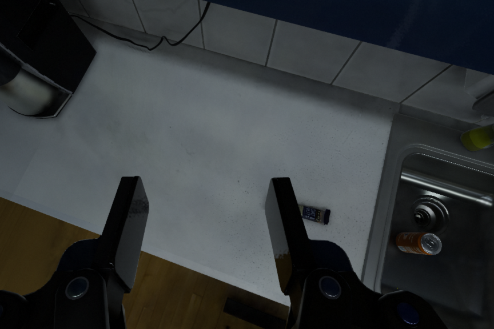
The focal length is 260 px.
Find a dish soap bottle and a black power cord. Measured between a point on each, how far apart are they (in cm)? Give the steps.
Dish soap bottle: pixel (475, 142), depth: about 68.8 cm
Black power cord: pixel (196, 24), depth: about 63.1 cm
Offset in the image plane: about 77.8 cm
Depth offset = 68.8 - 63.1 = 5.7 cm
Straight-line distance = sqrt(offset in the image plane^2 + depth offset^2) = sqrt(77.8^2 + 5.7^2) = 78.0 cm
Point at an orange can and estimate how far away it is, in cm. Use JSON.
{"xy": [406, 243], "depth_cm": 74.0}
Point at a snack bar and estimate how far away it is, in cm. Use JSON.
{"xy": [310, 213], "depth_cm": 67.7}
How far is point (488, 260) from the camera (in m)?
0.76
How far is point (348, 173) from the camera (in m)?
0.72
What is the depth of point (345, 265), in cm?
7.9
